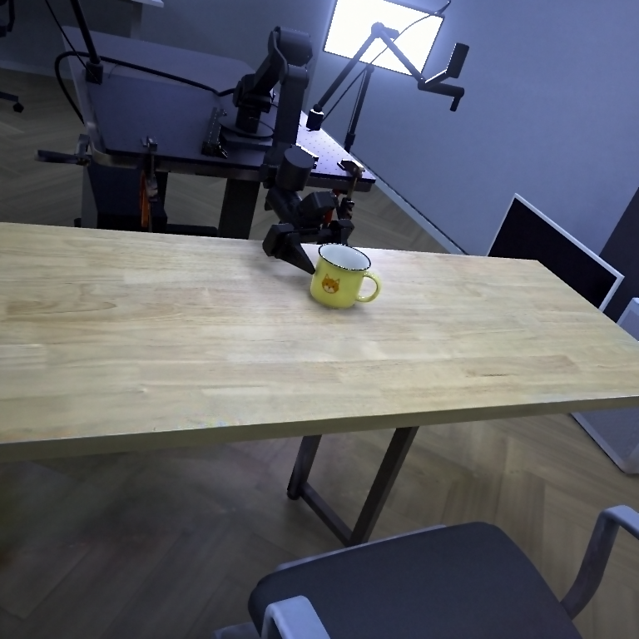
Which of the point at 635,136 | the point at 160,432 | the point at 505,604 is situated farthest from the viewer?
the point at 635,136

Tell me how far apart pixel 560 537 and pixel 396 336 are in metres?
1.058

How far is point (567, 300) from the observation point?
52.37 inches

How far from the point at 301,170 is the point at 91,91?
30.25 inches

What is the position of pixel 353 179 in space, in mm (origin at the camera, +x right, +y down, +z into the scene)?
(84, -349, 1435)

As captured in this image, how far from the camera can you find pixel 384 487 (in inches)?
49.33

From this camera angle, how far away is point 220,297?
3.139 feet

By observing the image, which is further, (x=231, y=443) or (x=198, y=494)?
(x=231, y=443)

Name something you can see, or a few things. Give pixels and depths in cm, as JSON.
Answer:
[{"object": "yellow mug", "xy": [337, 271], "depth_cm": 97.9}]

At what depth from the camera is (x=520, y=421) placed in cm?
209.5

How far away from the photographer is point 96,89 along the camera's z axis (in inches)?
58.56

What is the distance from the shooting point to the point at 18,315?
2.578 feet

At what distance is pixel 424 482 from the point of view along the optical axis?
171.1 centimetres

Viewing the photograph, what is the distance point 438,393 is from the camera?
89.1cm

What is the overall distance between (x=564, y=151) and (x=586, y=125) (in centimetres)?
14.4

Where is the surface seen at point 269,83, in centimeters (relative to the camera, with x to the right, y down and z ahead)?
(-11.0, -52.2, 127.7)

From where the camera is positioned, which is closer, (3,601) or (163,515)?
(3,601)

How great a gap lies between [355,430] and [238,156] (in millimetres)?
794
